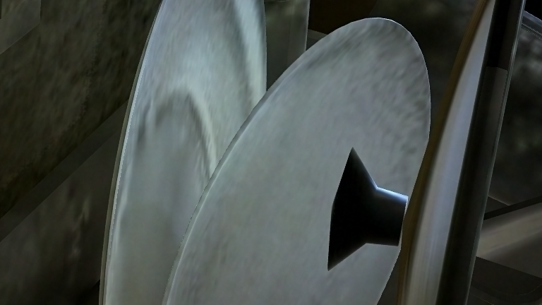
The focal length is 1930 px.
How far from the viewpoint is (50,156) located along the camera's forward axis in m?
1.06

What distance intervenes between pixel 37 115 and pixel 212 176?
12.86 inches

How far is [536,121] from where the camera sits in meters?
0.92

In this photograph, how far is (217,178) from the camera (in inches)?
28.97

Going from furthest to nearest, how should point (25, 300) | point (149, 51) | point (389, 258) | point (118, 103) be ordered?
point (118, 103), point (25, 300), point (389, 258), point (149, 51)

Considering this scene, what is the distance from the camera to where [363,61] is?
0.81 meters

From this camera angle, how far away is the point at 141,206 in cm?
73.6

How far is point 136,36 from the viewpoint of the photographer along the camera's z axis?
1.13 meters

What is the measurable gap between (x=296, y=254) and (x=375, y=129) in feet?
0.22

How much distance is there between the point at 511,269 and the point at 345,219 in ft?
1.48

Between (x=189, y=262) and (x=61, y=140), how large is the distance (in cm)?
33.5

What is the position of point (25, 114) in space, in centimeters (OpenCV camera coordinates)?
(-12.9, -2.0, 101.2)

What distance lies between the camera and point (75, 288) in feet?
3.35

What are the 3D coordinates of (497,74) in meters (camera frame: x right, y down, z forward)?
(0.058, -0.020, 0.498)

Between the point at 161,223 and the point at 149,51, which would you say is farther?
the point at 161,223

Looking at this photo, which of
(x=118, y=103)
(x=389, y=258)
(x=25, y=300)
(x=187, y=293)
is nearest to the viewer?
(x=187, y=293)

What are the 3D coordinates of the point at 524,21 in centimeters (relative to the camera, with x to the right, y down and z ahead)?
(12.6, -6.5, 95.6)

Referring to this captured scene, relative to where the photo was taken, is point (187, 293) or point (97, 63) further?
point (97, 63)

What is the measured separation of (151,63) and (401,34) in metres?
0.14

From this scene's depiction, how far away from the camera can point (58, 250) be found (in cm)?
98.9

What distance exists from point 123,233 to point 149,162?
36 mm

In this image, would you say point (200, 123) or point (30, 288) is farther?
point (30, 288)

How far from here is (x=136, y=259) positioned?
29.09 inches
